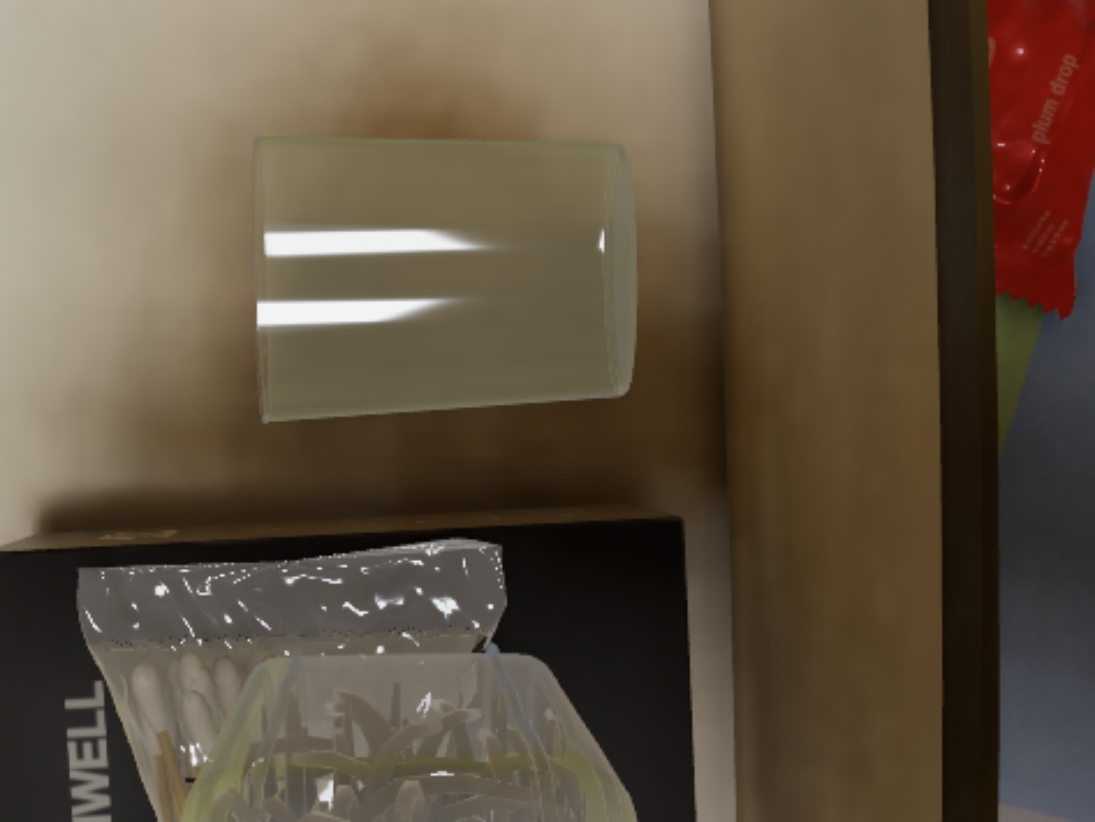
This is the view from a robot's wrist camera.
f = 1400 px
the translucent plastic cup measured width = 7.1 cm
